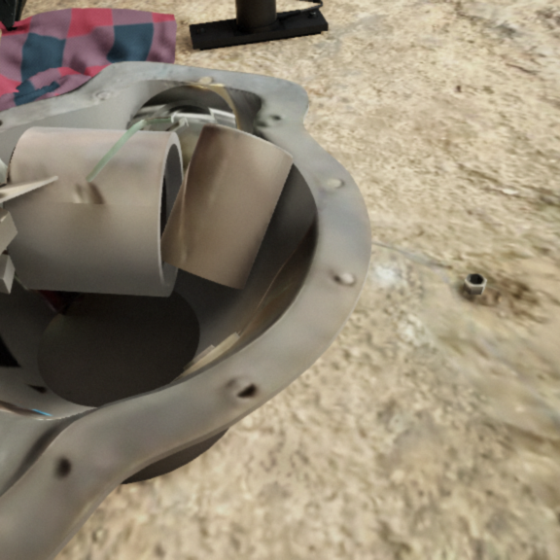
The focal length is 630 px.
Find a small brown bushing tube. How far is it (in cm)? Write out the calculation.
Pixel: (249, 177)
Edges: (198, 276), (251, 134)
Size in pixels = √((251 − 198)² + (276 − 134)²) = 152 px
Real size ≈ 9.5 cm
Distance from the camera = focal length × real size / size in pixels = 630 × 9.5 / 152 = 39.4 cm
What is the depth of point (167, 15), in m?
0.896
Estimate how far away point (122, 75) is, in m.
0.547
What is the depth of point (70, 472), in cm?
27.2
